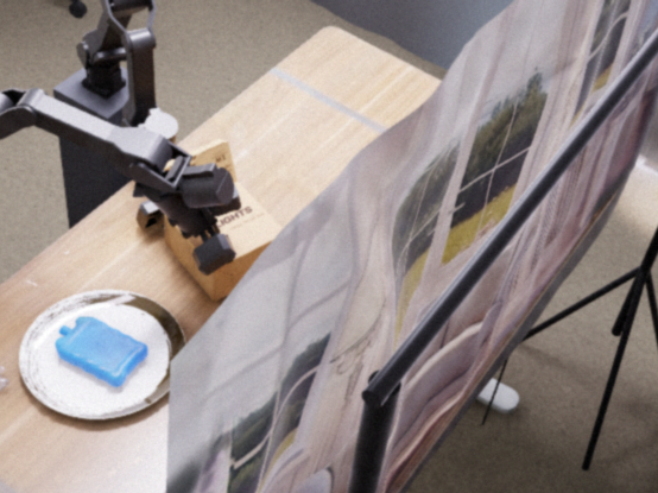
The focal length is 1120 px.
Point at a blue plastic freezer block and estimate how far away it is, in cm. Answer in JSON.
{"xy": [77, 348], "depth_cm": 178.7}
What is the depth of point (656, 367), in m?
3.085
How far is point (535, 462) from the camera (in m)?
2.825
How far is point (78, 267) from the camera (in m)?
1.936
